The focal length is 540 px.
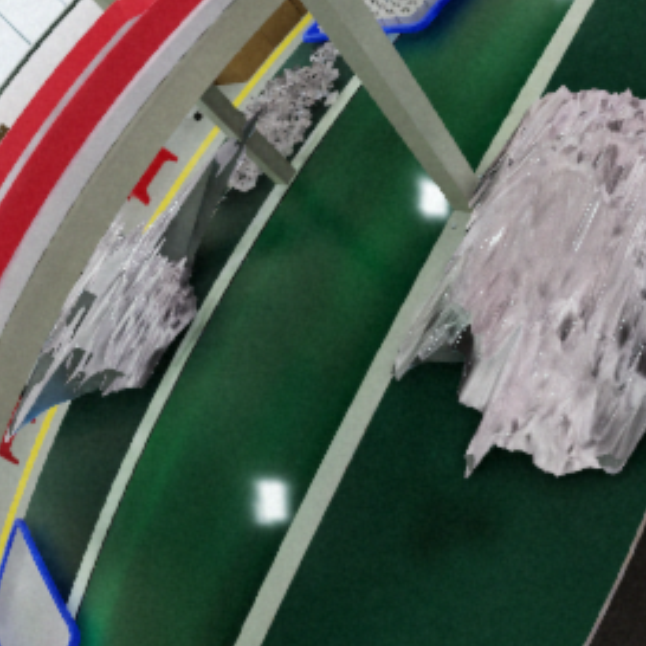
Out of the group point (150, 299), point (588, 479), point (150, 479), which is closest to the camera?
point (588, 479)

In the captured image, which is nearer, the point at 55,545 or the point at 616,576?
the point at 616,576

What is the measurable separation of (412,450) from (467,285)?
0.205m

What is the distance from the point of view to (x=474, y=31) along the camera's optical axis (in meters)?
0.934

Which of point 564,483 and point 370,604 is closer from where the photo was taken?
point 564,483

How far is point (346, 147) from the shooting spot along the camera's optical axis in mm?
981

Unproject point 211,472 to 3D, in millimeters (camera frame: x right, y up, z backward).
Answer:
(-182, -229, -827)

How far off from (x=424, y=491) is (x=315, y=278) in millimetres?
398

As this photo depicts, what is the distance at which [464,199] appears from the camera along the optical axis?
0.695m

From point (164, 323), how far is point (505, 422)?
70.0cm

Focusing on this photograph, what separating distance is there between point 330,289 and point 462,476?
1.215 ft

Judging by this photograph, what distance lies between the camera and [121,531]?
0.916 m

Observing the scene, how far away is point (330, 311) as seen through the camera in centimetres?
81.3

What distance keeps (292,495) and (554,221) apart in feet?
1.585

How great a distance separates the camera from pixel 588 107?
563 millimetres

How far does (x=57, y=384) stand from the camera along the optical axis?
1.135 meters

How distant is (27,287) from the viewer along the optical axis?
414 mm

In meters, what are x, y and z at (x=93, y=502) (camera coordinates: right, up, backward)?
(-0.483, -0.355, -1.010)

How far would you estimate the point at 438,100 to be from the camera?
0.890 m

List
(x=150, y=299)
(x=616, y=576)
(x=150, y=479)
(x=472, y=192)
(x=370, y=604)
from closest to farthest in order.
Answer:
(x=616, y=576), (x=370, y=604), (x=472, y=192), (x=150, y=479), (x=150, y=299)

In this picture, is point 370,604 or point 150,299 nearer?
point 370,604

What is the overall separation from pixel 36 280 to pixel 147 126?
159mm

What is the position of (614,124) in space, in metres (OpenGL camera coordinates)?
(0.322, 0.230, -0.524)
